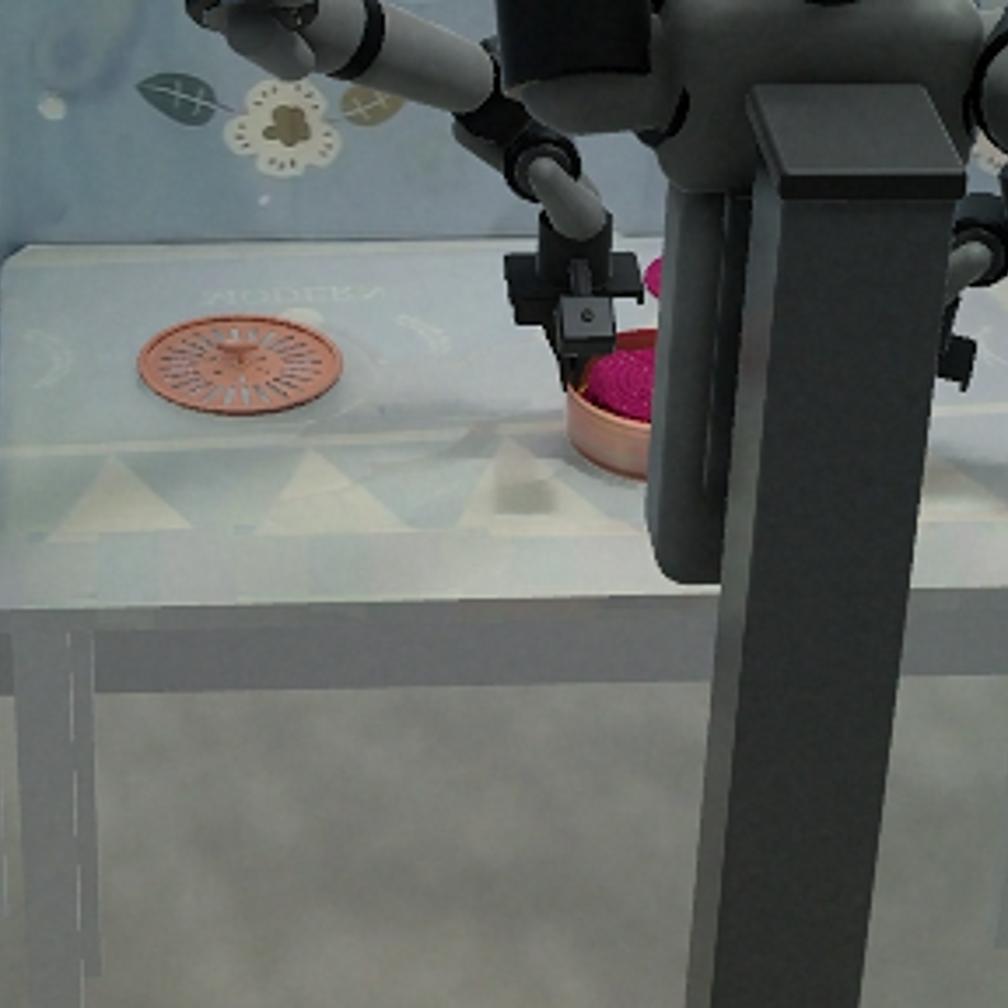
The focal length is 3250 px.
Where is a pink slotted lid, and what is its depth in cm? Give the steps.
Pixel: (232, 372)
Endpoints: (137, 365), (342, 365)
Apparent span = 342 - 137 = 205 px
Physical span ~ 16.3 cm
Depth = focal length * physical span / apparent span = 3250 * 16.3 / 205 = 258.4 cm
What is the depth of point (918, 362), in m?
1.92
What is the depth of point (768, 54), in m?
1.96
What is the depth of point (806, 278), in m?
1.88
